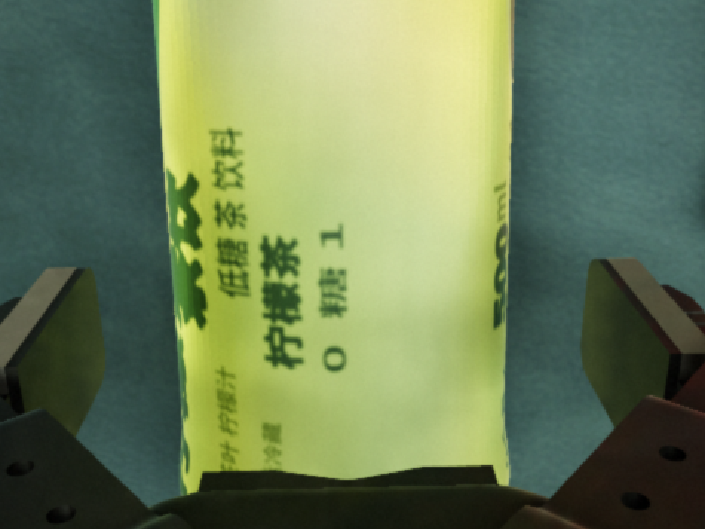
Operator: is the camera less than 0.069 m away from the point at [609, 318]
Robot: no
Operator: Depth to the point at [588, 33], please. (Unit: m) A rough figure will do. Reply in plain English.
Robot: The depth of the point at [588, 33] is 0.17 m.
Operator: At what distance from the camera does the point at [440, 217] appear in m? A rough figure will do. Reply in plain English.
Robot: From the viewpoint of this photo, the point at [440, 217] is 0.12 m away.
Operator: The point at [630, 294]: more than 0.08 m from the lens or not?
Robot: yes
